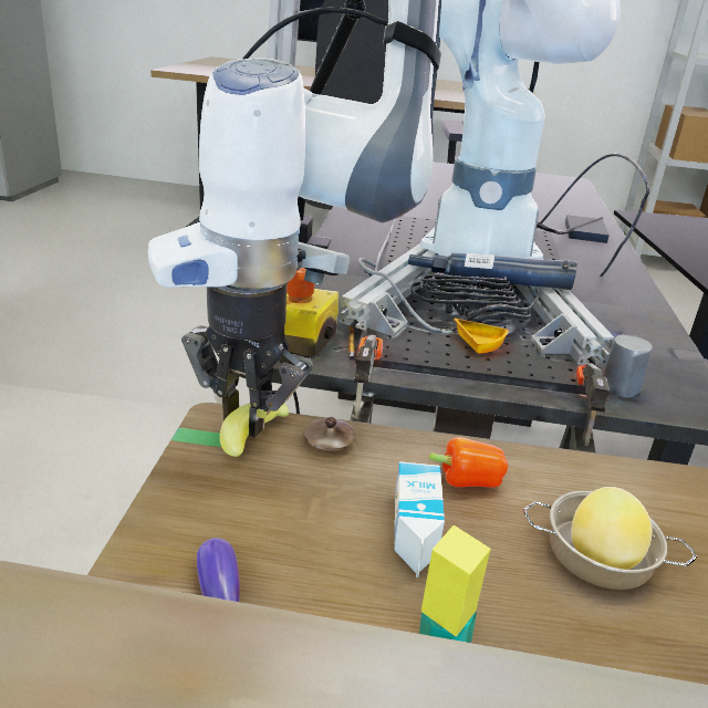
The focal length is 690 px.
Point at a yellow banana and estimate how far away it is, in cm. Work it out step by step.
Location: (228, 438)
Opposite edges: (221, 428), (248, 430)
Size in the image = sqrt((248 - 221)^2 + (430 - 428)^2) = 27 px
Actual size: about 2.8 cm
Distance = focal length * actual size / size in the image = 690 * 2.8 / 27 = 71.6 cm
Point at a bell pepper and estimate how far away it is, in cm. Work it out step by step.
Location: (467, 457)
Opposite edges: (439, 461), (507, 461)
Size in the image = 507 - 439 = 68 px
Actual size: about 6.6 cm
Distance = focal length * actual size / size in the image = 690 * 6.6 / 68 = 67.0 cm
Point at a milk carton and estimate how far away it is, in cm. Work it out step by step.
Location: (426, 492)
Opposite edges: (395, 519), (444, 519)
Size in the image = 444 - 395 = 49 px
Actual size: about 4.2 cm
Distance = focal length * actual size / size in the image = 690 * 4.2 / 49 = 59.1 cm
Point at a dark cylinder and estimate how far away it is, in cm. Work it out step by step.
Location: (517, 268)
Opposite edges: (408, 258), (575, 275)
Size in the image = sqrt((575 - 408)^2 + (275 - 258)^2) = 168 px
Actual size: about 23.5 cm
Distance = focal length * actual size / size in the image = 690 * 23.5 / 168 = 96.5 cm
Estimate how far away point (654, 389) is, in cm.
85.4
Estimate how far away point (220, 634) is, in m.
0.36
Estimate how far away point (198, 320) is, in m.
2.52
